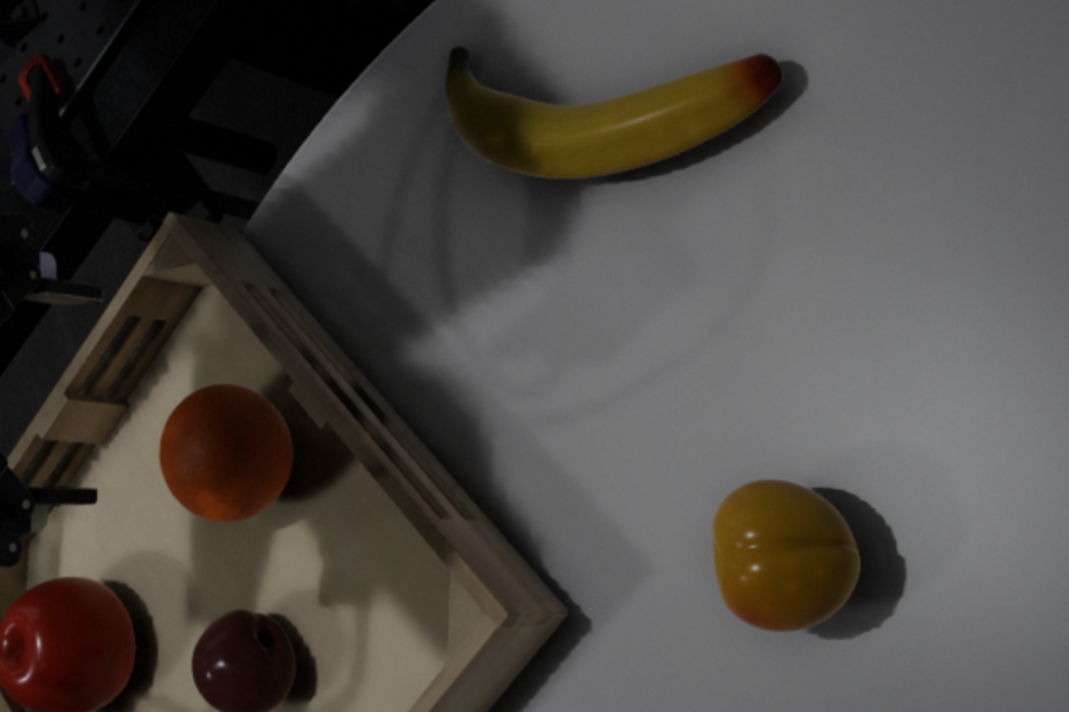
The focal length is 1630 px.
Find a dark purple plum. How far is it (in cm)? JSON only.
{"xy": [228, 650], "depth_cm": 81.9}
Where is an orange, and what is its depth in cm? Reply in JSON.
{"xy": [234, 463], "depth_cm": 82.0}
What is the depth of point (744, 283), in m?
0.728
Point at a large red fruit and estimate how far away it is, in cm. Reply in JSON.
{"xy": [38, 640], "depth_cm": 87.3}
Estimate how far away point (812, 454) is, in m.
0.696
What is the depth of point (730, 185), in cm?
74.1
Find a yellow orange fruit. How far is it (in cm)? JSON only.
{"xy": [779, 581], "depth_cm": 63.7}
